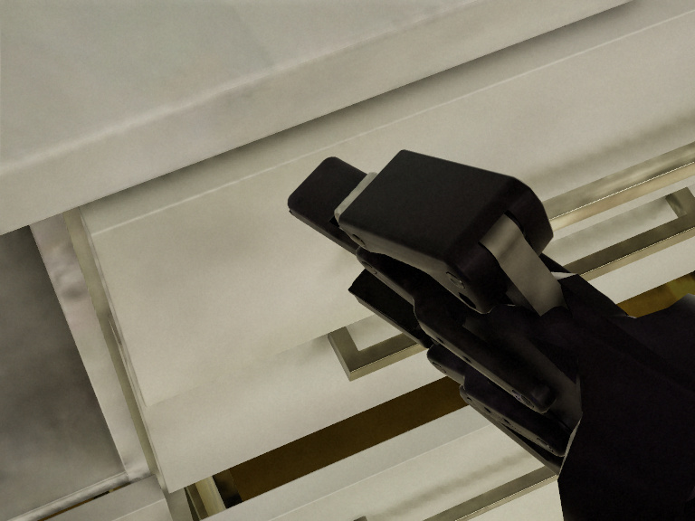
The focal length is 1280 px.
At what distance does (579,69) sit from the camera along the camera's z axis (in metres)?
0.527

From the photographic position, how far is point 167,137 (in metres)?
0.462

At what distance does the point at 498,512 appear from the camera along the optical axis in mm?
1037

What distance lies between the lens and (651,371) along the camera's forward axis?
291 millimetres

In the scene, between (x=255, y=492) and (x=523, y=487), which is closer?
(x=523, y=487)

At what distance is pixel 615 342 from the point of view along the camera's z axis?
0.299m

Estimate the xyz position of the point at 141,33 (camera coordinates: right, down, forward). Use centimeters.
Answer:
(-7.5, -8.3, 46.7)

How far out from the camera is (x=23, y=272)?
2.914 ft

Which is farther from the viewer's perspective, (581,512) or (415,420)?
(415,420)

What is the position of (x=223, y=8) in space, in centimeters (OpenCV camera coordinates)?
(-4.6, -9.3, 47.3)

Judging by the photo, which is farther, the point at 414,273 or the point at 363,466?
the point at 363,466

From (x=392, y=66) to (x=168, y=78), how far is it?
8.8 centimetres

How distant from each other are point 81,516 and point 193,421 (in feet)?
0.414

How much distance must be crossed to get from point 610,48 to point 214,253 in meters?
0.183

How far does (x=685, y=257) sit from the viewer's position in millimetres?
869

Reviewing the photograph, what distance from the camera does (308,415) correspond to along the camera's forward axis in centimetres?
80.7

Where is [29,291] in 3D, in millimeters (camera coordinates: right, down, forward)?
(-220, 22, 881)

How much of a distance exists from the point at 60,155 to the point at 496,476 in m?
0.582

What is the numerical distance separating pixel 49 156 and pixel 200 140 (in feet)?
0.192

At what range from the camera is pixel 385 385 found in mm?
822

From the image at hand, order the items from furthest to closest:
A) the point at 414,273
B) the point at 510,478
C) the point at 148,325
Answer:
the point at 510,478
the point at 148,325
the point at 414,273

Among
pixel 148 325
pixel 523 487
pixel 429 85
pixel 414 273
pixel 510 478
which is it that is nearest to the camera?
pixel 414 273

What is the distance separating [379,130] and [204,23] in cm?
8.0
